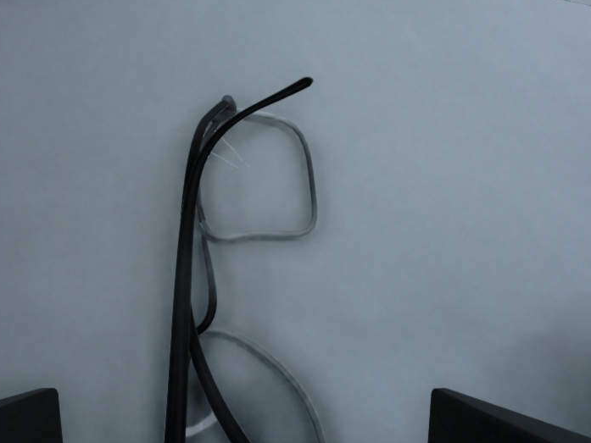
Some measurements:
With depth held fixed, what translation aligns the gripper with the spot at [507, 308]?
82 millimeters right, then 1 millimeter up
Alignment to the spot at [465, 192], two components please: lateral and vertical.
80 millimeters right, then 37 millimeters up
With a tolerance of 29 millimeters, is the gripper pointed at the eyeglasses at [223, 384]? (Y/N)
Y
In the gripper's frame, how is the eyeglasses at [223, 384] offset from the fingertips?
9 millimeters left, then 16 millimeters down, then 37 millimeters forward
